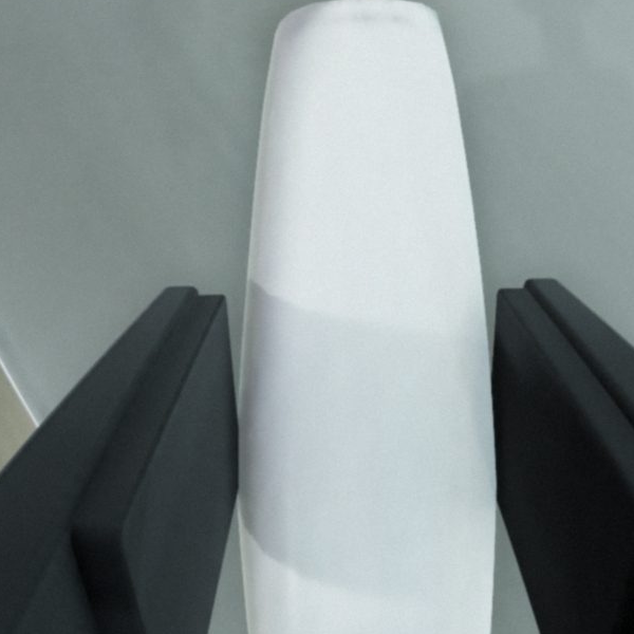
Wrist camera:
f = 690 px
Query: Compute the depth of point x=523, y=87 in camera coordinates. [mm] Use a full sentence.
Result: Point x=523, y=87 appears at a camera distance of 118 mm.
Query: how far is the white handled pastry wheel seen at x=338, y=369 from point x=0, y=147 in real life
[mm] Use a full sentence.
Result: Point x=0, y=147 and the white handled pastry wheel seen at x=338, y=369 sit about 89 mm from each other.
Query: Depth reading at point x=336, y=272 (mm)? Use a full sentence.
Result: The distance from the camera to point x=336, y=272 is 71 mm.
